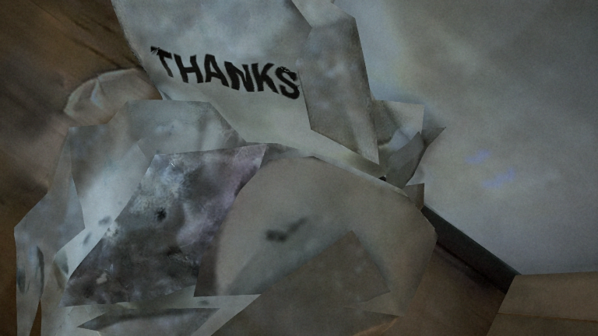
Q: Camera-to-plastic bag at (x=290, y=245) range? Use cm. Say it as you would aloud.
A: Thirty centimetres
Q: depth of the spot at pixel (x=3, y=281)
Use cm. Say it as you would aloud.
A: Sixty-three centimetres
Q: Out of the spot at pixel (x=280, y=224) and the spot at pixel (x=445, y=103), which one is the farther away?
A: The spot at pixel (x=445, y=103)
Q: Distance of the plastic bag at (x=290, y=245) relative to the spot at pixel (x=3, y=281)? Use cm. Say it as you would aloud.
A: Fifty-four centimetres
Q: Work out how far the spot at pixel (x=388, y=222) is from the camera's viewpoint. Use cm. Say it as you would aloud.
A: Thirty centimetres
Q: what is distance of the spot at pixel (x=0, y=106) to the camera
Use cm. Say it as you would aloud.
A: Sixty-nine centimetres
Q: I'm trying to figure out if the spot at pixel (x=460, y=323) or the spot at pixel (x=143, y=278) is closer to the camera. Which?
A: The spot at pixel (x=143, y=278)
